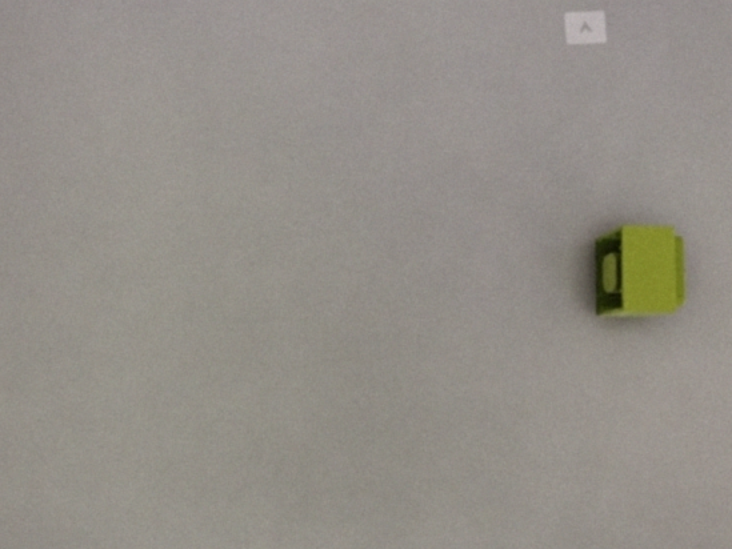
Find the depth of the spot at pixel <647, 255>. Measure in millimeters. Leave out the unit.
260
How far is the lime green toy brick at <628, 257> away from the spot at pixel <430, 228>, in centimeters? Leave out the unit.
7.9
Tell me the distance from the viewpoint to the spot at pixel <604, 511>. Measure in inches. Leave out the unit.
11.1
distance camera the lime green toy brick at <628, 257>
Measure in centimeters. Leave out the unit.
26.0
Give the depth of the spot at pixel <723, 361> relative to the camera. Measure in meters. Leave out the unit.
0.287
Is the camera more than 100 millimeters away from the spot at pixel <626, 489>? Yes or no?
Yes.
